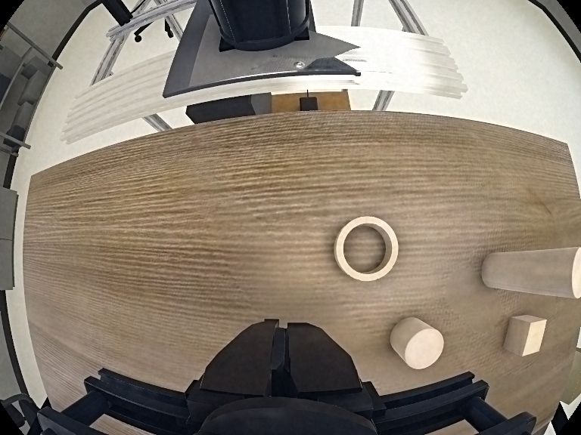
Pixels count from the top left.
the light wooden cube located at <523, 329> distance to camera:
11.3 cm
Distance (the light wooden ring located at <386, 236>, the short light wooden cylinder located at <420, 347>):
7.7 cm
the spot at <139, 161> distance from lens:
18.5 cm
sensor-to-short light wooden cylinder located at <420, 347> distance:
11.6 cm
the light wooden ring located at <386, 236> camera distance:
14.8 cm
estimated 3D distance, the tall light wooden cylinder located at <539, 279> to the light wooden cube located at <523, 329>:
8.0 cm
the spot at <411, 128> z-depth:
16.8 cm
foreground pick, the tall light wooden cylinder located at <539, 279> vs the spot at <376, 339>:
the tall light wooden cylinder located at <539, 279>
